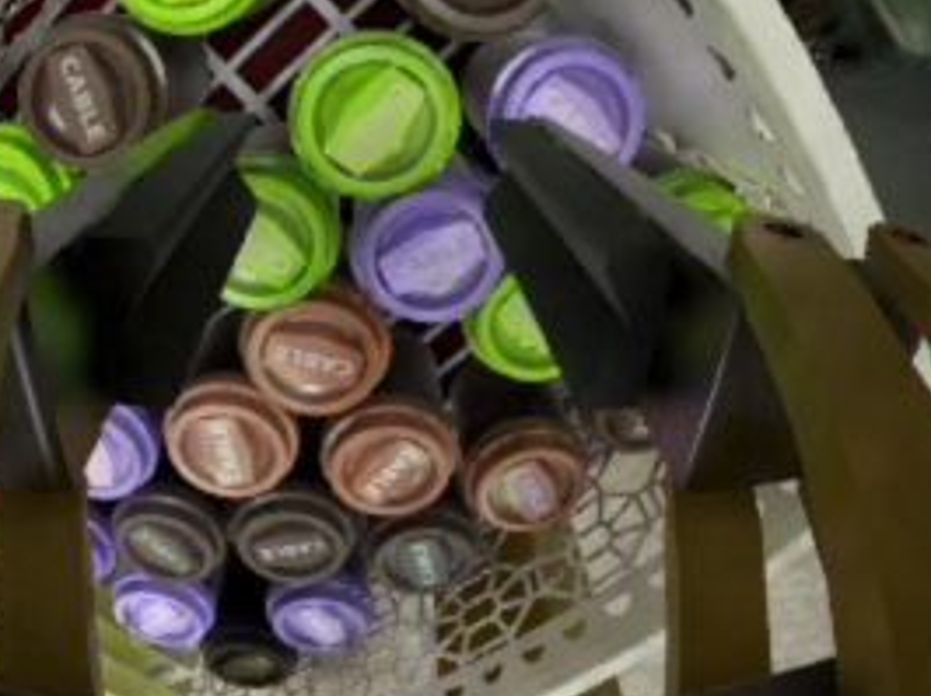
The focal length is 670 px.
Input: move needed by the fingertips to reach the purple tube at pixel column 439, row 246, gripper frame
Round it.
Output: Right by 2cm, down by 4cm, forward by 6cm.
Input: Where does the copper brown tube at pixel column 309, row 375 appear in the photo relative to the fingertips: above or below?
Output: Below.
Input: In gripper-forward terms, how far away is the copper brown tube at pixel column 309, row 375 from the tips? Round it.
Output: 6cm.
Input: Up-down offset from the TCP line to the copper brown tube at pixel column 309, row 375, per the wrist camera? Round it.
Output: Down by 9cm.
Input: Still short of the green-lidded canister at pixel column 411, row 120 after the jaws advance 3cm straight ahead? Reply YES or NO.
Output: YES.
